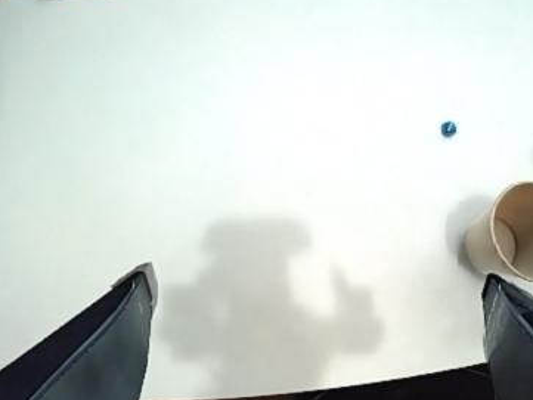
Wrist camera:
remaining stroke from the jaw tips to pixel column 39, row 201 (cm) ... 25.9
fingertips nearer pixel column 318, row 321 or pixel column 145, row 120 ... pixel column 318, row 321
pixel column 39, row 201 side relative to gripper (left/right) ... left
